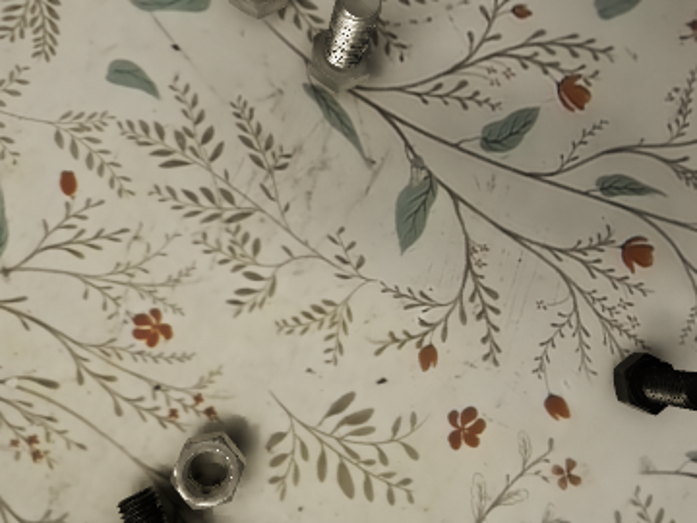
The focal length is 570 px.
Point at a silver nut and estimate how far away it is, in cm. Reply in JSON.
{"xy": [194, 448], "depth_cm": 19.9}
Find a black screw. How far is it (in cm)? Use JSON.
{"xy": [140, 520], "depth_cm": 19.2}
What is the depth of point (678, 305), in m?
0.24
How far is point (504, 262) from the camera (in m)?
0.23
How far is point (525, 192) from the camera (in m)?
0.24
